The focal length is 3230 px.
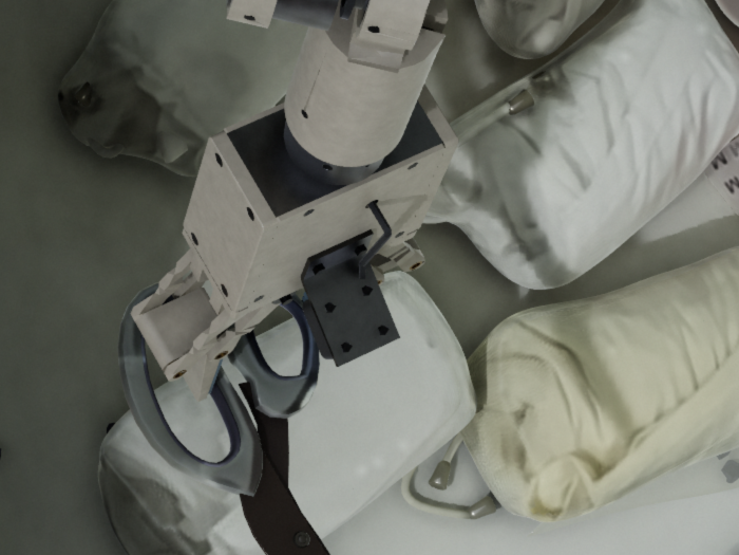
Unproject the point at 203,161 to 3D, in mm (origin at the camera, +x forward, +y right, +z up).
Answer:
(1148, -59, 41)

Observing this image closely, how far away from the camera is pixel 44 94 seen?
5.041 feet

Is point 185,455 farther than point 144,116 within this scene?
No

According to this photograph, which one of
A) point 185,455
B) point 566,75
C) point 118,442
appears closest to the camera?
point 185,455

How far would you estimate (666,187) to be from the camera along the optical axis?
1.580 meters

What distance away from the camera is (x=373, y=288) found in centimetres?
119.9

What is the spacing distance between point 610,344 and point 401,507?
128mm

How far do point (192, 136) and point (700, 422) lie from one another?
0.918 feet

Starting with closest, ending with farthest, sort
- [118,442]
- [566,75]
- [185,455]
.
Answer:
[185,455] < [118,442] < [566,75]

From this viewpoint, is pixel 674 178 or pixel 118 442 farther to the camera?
pixel 674 178

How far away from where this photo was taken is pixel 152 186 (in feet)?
5.072

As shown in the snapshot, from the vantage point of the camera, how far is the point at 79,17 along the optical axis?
1551 millimetres

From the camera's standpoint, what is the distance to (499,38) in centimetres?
159.2

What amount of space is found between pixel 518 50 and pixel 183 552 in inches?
12.06

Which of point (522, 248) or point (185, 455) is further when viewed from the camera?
point (522, 248)

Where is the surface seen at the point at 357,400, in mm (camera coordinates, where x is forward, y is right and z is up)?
(1490, -6, -57)

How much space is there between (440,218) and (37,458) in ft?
0.767

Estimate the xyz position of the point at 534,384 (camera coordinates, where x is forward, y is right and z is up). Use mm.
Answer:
(1541, 79, -51)

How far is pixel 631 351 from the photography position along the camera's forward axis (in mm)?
1546

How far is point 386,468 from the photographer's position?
1.497 m

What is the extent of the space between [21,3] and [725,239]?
15.02 inches

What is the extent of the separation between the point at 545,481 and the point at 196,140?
233mm

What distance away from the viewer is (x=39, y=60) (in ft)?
5.050
